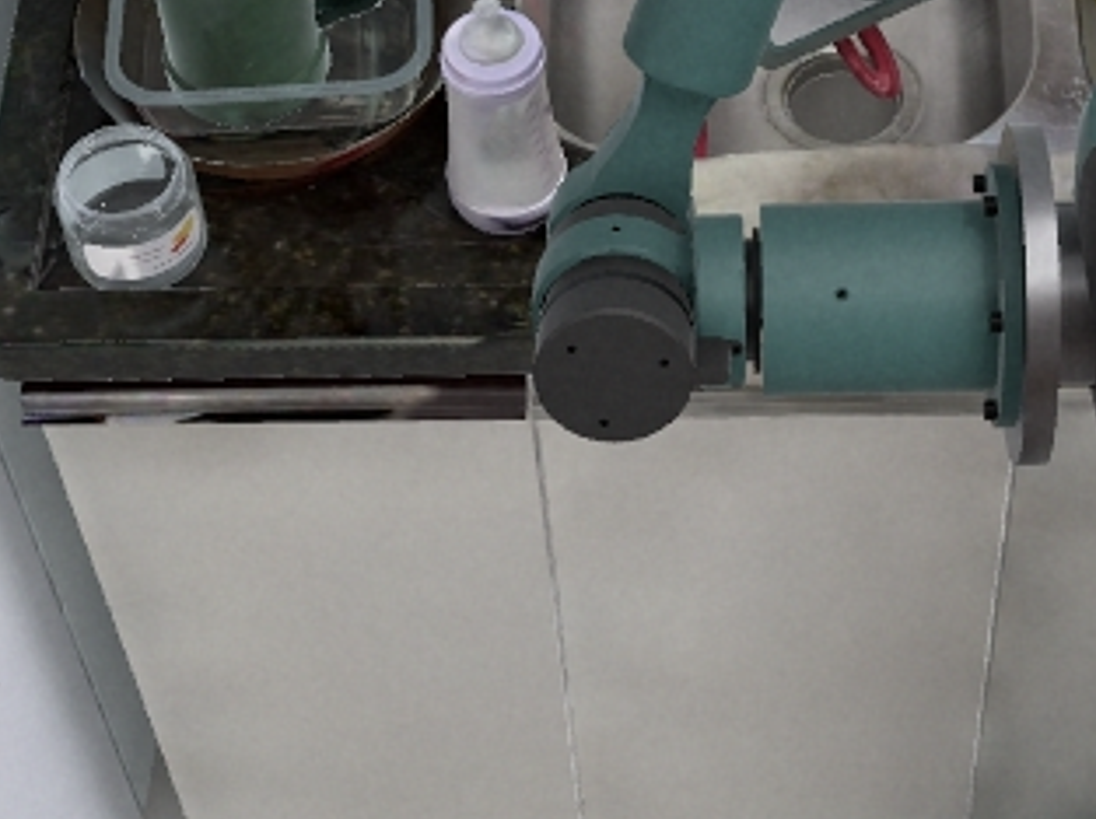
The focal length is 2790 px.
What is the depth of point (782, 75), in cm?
208.6
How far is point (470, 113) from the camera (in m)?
1.648
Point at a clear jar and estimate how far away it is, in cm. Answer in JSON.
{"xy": [113, 197], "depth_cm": 173.0}
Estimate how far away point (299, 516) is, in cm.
183.4
